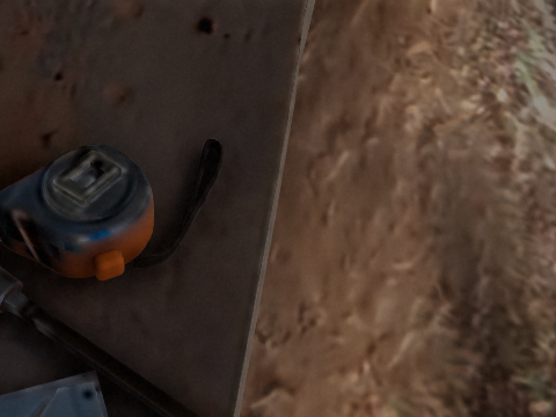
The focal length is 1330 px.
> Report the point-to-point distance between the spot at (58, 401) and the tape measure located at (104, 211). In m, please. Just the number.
0.086
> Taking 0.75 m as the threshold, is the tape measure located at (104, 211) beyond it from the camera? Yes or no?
no
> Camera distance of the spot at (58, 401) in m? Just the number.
0.544
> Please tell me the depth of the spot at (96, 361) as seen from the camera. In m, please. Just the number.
0.562
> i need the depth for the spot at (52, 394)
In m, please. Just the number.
0.553
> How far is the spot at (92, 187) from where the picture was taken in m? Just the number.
0.584
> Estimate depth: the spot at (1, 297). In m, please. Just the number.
0.573
